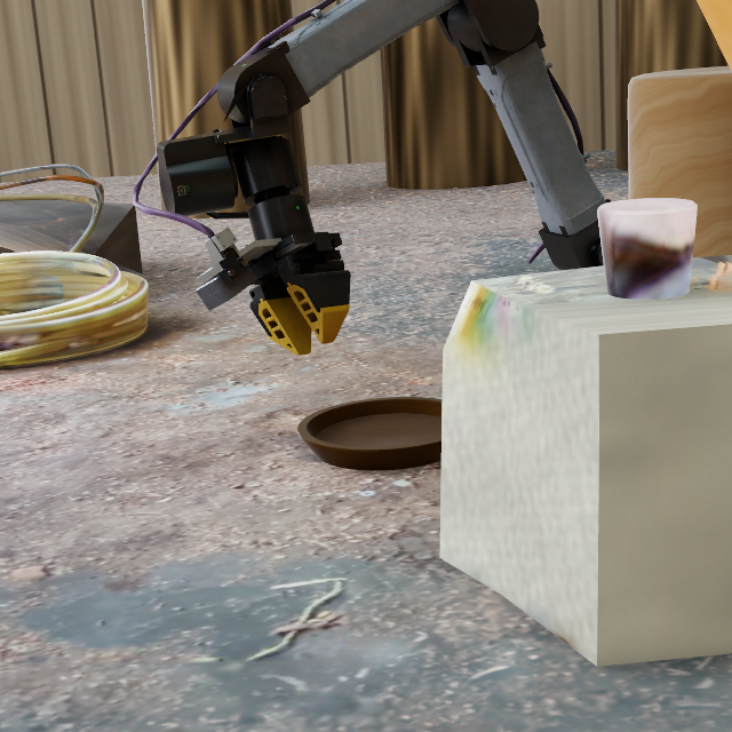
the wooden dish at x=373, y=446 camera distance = 113.3 cm
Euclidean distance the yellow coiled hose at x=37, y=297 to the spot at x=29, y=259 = 5.9 cm
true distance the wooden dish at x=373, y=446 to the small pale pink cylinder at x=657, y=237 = 43.7 cm
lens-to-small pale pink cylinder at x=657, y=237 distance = 75.6 cm
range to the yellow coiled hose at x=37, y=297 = 187.5 cm
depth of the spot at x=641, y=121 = 178.7 cm
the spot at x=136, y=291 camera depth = 168.7 cm
